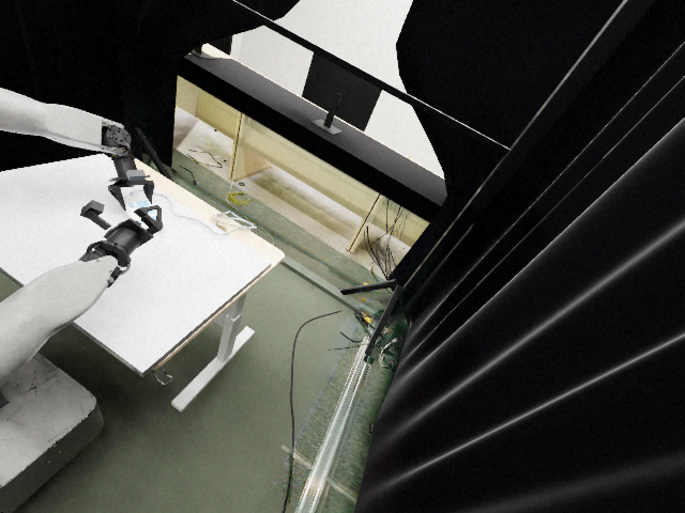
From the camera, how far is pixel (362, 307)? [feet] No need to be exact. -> 6
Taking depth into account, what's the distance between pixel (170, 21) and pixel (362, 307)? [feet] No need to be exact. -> 7
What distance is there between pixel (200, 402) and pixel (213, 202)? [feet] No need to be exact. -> 5
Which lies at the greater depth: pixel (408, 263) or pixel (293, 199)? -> pixel (293, 199)
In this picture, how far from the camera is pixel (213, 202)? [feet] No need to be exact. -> 7
